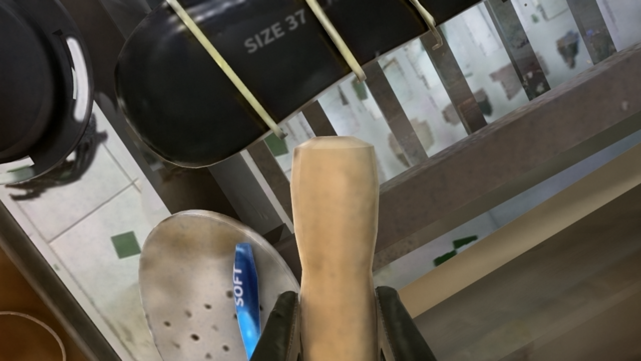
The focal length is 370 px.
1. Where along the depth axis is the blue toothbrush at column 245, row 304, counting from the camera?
6.5 inches.
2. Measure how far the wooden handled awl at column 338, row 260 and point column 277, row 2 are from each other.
3.5 inches.
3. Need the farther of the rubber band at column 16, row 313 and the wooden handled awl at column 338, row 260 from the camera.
The rubber band.
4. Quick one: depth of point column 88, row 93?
6.4 inches.
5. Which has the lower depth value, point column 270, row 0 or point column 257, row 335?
Point column 270, row 0.
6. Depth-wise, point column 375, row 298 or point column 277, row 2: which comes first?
Point column 375, row 298.
